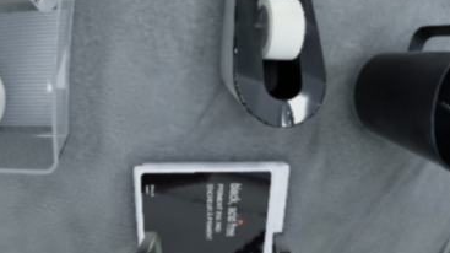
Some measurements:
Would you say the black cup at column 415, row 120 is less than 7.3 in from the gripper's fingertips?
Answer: yes
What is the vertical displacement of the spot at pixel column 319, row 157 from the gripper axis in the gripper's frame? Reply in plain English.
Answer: I'd say 0.8 in up.
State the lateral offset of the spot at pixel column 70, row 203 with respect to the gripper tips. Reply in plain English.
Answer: Estimate: 4.9 in to the left.
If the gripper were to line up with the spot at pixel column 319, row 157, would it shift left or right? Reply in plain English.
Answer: Looks like right.
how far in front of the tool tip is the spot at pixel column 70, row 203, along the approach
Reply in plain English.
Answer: Close to 2.7 in.
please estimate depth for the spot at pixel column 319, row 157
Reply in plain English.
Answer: That's 10.7 in.
